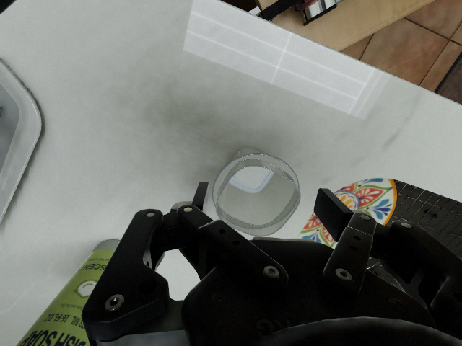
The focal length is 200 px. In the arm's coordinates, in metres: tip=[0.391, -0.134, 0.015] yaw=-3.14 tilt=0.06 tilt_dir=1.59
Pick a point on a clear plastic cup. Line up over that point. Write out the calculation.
Clear plastic cup: pixel (251, 207)
Spot straight below the gripper: (253, 165)
Offset right in the picture ≈ 0.000 m
Offset up in the picture ≈ -0.037 m
Picture right, in the arm's axes = (cos(yaw), sin(yaw)) = (cos(-3.14), sin(-3.14)) = (-1.000, -0.002)
Picture up, in the arm's axes = (-sin(yaw), cos(yaw)) = (0.002, -1.000)
Move = offset right * picture right + offset up * picture up = 0.000 * (-1.000, -0.002) + (-0.037) * (0.002, -1.000) = (0.000, 0.037) m
Goal = tip + move = (0.391, -0.134) + (0.000, 0.037) = (0.391, -0.097) m
Length of the move = sqrt(0.000^2 + 0.037^2) = 0.037 m
Already lined up (within 0.02 m)? 0.037 >= 0.02, so no
